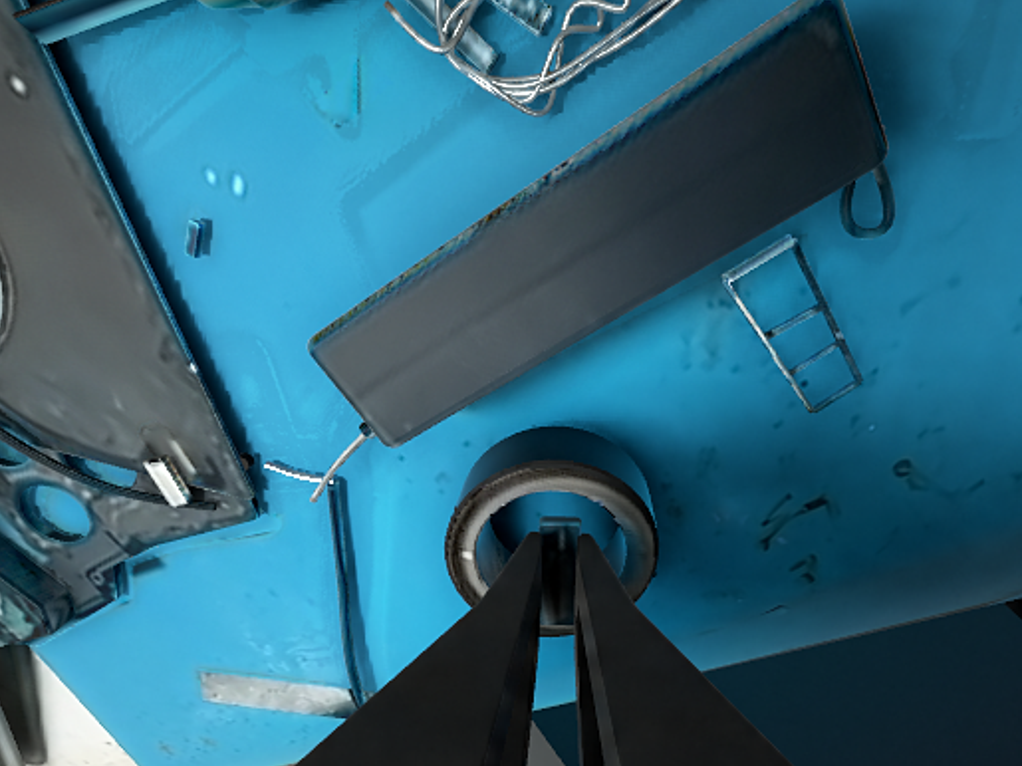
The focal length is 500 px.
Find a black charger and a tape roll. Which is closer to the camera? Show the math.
Black charger: pixel (564, 278), depth ≈ 7.8 cm
Tape roll: pixel (509, 461), depth ≈ 11.2 cm
Depths: 7.8 < 11.2
Closer: black charger
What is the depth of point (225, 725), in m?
0.181
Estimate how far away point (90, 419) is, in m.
0.123
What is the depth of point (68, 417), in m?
0.123
